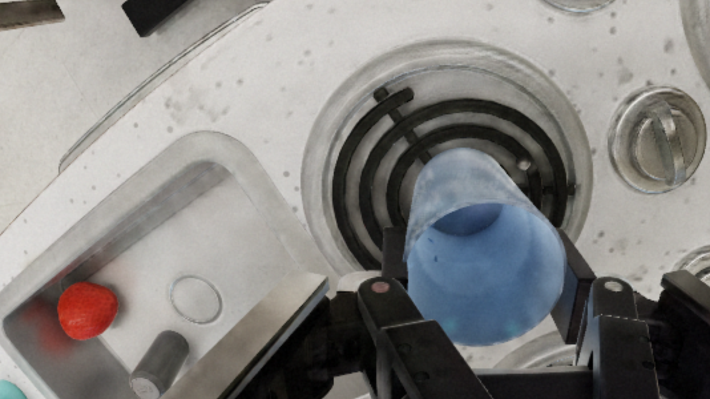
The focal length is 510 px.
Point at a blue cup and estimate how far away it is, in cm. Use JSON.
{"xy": [485, 249], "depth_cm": 19.3}
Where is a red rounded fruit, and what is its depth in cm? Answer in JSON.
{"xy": [95, 311], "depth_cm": 32.1}
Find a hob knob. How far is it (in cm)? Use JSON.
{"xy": [673, 136], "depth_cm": 19.7}
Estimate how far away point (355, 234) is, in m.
0.23
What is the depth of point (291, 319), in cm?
10.3
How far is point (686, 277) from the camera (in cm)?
11.6
